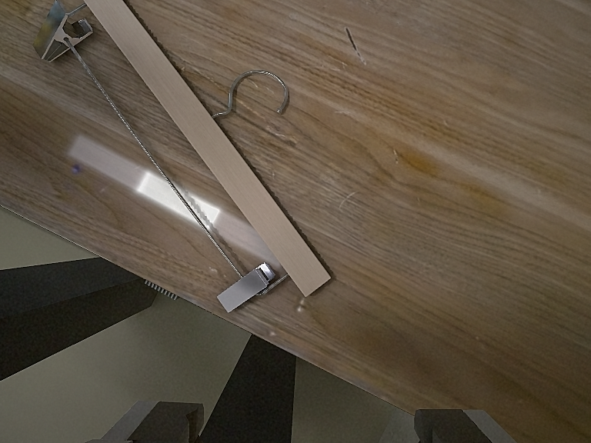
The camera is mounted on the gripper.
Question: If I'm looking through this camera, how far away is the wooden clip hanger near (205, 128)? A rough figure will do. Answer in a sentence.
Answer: The wooden clip hanger near (205, 128) has a depth from the camera of 29 cm.

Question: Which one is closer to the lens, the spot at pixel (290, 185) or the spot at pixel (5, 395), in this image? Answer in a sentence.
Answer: In this photo, of the spot at pixel (290, 185) and the spot at pixel (5, 395), the one closer to the camera is the spot at pixel (290, 185).

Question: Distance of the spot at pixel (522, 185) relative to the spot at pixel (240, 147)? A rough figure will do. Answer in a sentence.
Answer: Between the spot at pixel (240, 147) and the spot at pixel (522, 185), the distance is 25 cm.

